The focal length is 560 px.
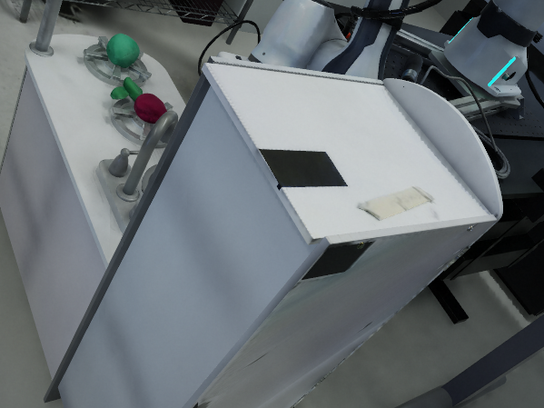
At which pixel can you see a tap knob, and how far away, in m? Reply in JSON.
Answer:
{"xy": [117, 169], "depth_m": 0.933}

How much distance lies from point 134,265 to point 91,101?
41.8 cm

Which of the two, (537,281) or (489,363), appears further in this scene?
(537,281)

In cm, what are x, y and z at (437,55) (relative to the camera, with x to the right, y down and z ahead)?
(37.1, -33.2, 125.9)

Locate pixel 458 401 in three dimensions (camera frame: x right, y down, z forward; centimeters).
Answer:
(51.6, 54.6, 154.8)

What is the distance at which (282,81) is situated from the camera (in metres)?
0.652

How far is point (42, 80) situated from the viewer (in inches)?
41.01

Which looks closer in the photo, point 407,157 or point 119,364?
point 407,157

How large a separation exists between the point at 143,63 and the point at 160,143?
0.252 m

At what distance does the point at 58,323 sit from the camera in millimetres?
1031

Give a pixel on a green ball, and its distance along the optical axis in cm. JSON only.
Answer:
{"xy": [125, 53], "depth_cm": 112.7}

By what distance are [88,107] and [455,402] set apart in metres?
1.230

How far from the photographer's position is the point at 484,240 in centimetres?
163.1

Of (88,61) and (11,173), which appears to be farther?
(11,173)

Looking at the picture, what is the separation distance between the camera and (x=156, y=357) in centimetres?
76.3

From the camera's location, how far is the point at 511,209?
164.2 cm

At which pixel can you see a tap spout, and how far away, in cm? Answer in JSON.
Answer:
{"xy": [160, 126], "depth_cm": 85.5}

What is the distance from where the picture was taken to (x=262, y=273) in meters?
0.578

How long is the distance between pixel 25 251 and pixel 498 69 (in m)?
1.050

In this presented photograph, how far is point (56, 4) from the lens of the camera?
102.5 cm

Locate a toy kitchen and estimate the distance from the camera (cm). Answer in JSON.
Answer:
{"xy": [410, 95], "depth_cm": 75.8}
